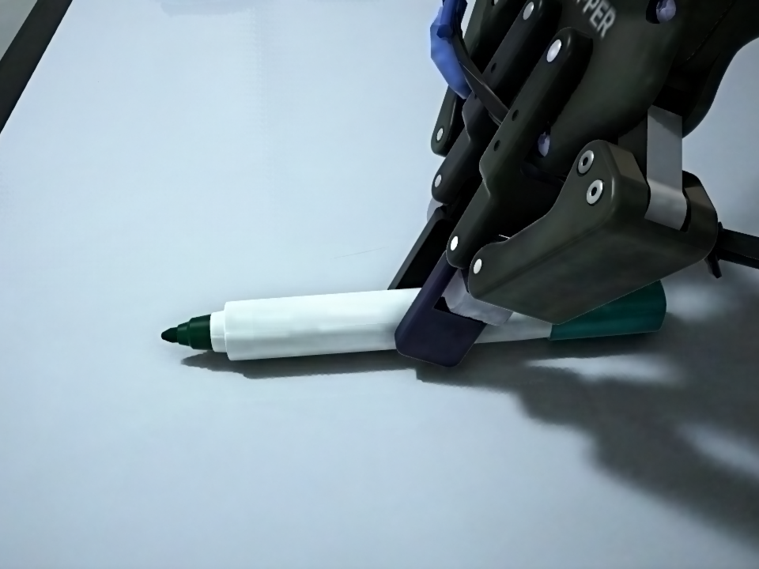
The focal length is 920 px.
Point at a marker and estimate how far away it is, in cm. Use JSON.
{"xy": [386, 312], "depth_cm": 28.0}
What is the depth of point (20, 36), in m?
0.505
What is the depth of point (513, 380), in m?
0.278
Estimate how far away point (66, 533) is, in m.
0.246
